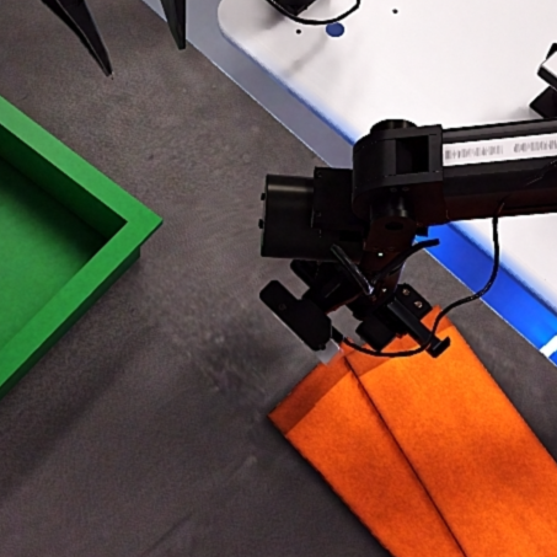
Is the surface at (496, 158) nearer to the camera than the surface at (501, 358), or the other way round? The surface at (496, 158).
Is the surface at (292, 209) more than 0.6m from where the picture was taken? (Y/N) Y.
distance from camera to the surface at (424, 64)? A rough figure will do. 1.3m.
What distance separates the surface at (501, 358) from the surface at (102, 241)? A rough figure will do. 0.4m.
the depth at the surface at (502, 266)? A rough figure will do. 1.3m.
Please tell me the depth of the surface at (430, 48) as seen from the camera. A rough figure will do. 1.3m.
